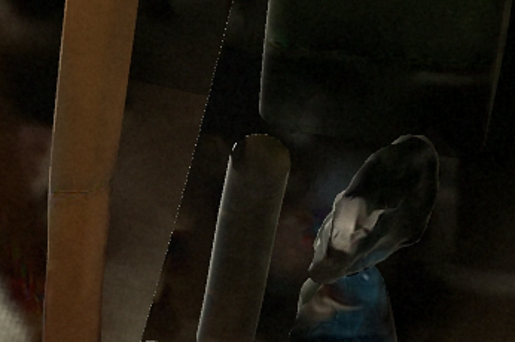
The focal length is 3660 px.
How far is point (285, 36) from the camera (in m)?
2.553
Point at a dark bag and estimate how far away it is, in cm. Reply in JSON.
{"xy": [405, 165], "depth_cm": 237.5}
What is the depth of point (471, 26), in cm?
249.9
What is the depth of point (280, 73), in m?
2.586
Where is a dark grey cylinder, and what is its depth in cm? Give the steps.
Location: (244, 272)
Endpoints: (214, 234), (273, 246)
Apparent size = √((273 - 214)² + (246 - 234)²) = 60 px
Physical size ≈ 3.8 cm
Distance from the camera = focal length × physical size / apparent size = 3660 × 3.8 / 60 = 231.8 cm
